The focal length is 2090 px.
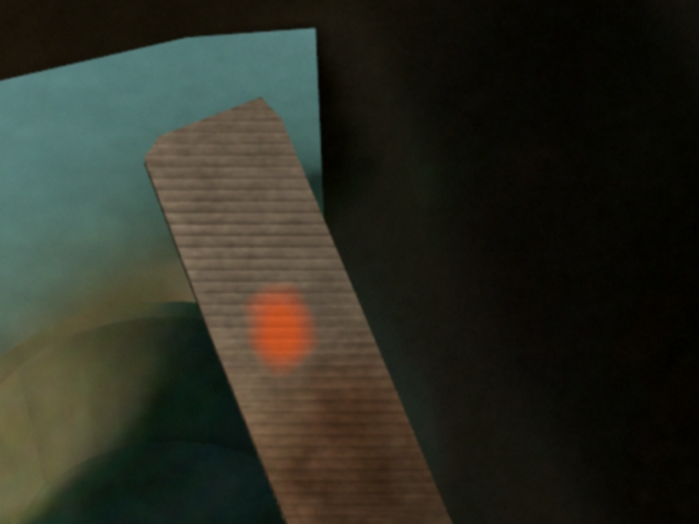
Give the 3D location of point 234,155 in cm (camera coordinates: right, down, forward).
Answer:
(-2.2, -2.0, 39.5)

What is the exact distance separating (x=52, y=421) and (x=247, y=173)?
0.201 ft

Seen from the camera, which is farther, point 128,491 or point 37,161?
point 37,161

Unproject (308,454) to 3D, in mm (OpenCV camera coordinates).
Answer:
(-7, 31, 337)

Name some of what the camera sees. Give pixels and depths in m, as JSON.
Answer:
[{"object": "flat ridged blade", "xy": [294, 418], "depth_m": 0.343}]

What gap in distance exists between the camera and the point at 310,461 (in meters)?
0.34

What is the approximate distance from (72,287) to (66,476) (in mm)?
55

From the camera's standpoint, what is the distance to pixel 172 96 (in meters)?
0.46

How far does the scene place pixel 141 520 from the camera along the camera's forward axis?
0.36 m

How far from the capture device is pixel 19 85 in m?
0.47

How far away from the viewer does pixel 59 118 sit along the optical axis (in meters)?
0.46

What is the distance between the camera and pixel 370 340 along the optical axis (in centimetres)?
35.8

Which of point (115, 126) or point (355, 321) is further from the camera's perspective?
point (115, 126)

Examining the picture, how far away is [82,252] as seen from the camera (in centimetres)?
42.3

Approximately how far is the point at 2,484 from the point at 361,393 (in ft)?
0.21

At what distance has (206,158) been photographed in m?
0.39

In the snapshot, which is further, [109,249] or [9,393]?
[109,249]
